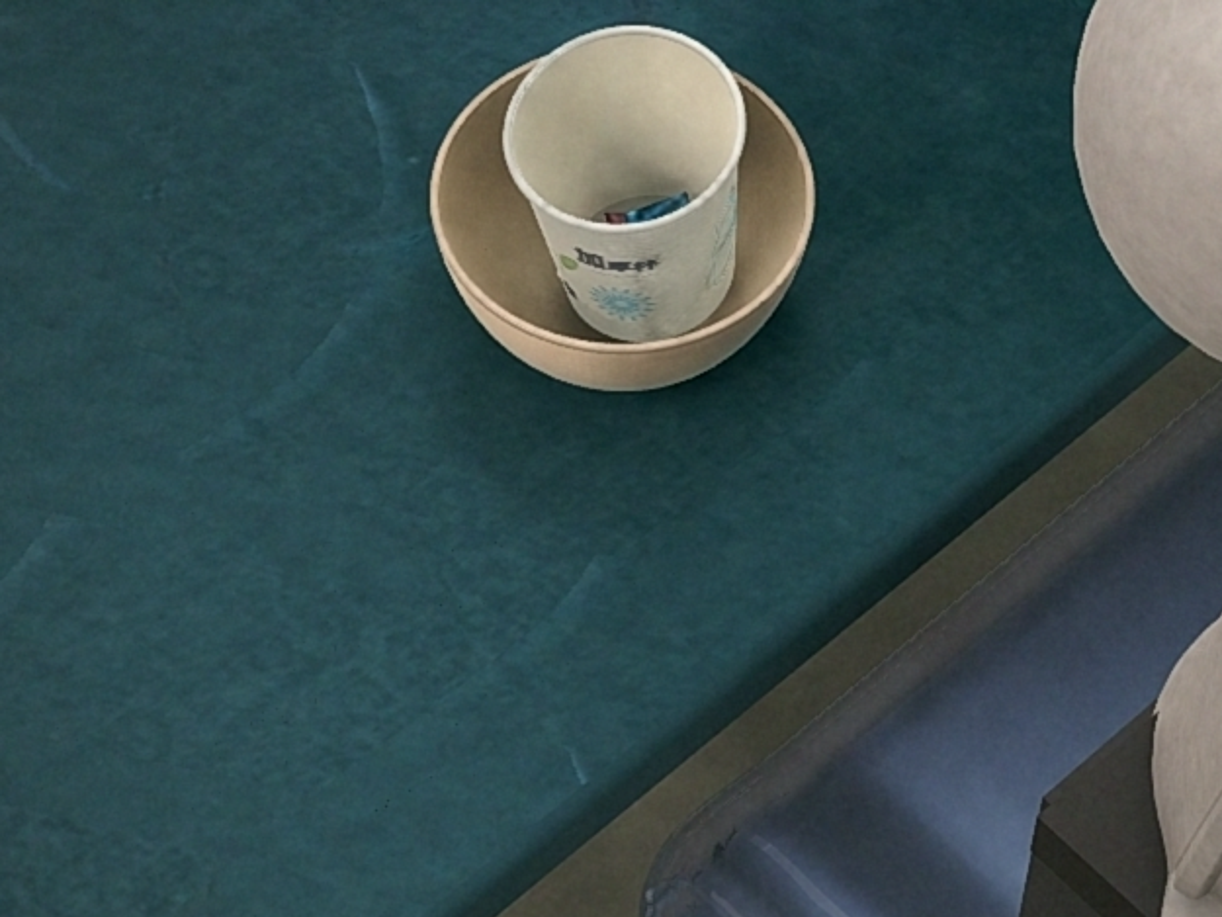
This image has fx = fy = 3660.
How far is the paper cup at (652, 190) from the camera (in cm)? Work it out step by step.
True span ≈ 9.6 cm
Endpoints: (580, 36), (710, 314)
Apparent span = sqrt((710 - 580)^2 + (314 - 36)^2) = 307 px
Depth = focal length * true span / apparent span = 3660 * 9.6 / 307 = 114.4 cm
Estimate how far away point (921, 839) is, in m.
1.452
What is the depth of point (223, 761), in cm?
106.5
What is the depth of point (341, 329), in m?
1.148
